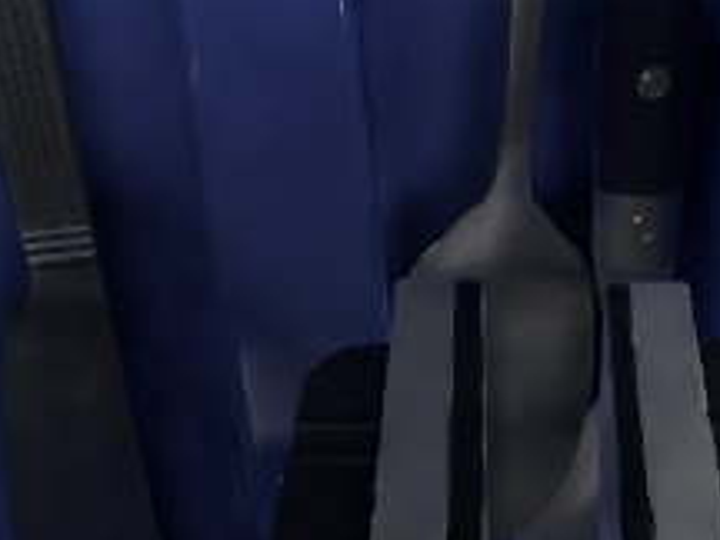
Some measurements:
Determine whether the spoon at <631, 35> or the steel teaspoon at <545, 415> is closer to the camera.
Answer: Closer: the spoon
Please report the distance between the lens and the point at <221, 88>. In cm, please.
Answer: 18 cm, roughly.
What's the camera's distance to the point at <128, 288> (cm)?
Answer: Approximately 20 cm.
